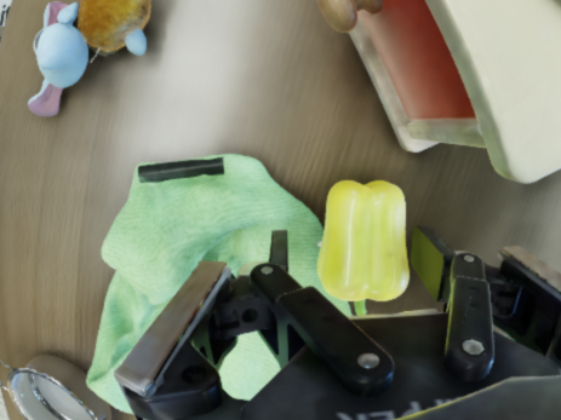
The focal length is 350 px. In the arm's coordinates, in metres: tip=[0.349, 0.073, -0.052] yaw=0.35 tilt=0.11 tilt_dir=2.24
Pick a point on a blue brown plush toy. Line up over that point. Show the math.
Blue brown plush toy: pixel (109, 18)
Going straight down, the gripper lands at: (344, 228)
Offset right in the picture ≈ -0.111 m
Offset up in the picture ≈ 0.118 m
Picture right, in the arm's axes = (cos(yaw), sin(yaw)) = (cos(0.35), sin(0.35)) = (0.939, 0.343)
Picture up, in the arm's axes = (-sin(yaw), cos(yaw)) = (-0.343, 0.939)
Move = offset right × picture right + offset up × picture up = -0.111 × (0.939, 0.343) + 0.118 × (-0.343, 0.939) = (-0.145, 0.073) m
New position = tip + move = (0.349, 0.073) + (-0.145, 0.073) = (0.204, 0.146) m
Length of the move = √((-0.145)² + 0.073²) = 0.162 m
Lined up before moving (within 0.02 m)? 0.162 ≥ 0.02, so no
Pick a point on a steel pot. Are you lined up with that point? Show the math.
Steel pot: pixel (41, 397)
Going straight down, the gripper lands at: (344, 228)
Offset right in the picture ≈ -0.268 m
Offset up in the picture ≈ -0.158 m
Picture right, in the arm's axes = (cos(yaw), sin(yaw)) = (cos(0.35), sin(0.35)) = (0.939, 0.343)
Picture up, in the arm's axes = (-sin(yaw), cos(yaw)) = (-0.343, 0.939)
Move = offset right × picture right + offset up × picture up = -0.268 × (0.939, 0.343) + (-0.158) × (-0.343, 0.939) = (-0.197, -0.240) m
New position = tip + move = (0.349, 0.073) + (-0.197, -0.240) = (0.152, -0.167) m
Length of the move = √((-0.197)² + (-0.240)²) = 0.310 m
Lined up (within 0.02 m)? 0.310 ≥ 0.02, so no
